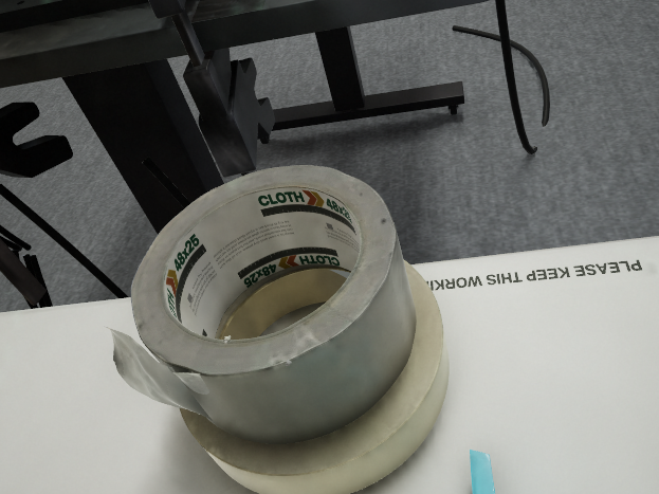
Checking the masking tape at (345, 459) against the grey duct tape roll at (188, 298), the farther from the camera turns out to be the grey duct tape roll.
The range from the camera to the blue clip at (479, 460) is 20.1 cm.
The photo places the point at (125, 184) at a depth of 176.9 cm.
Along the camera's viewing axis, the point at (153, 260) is 23.3 cm out.
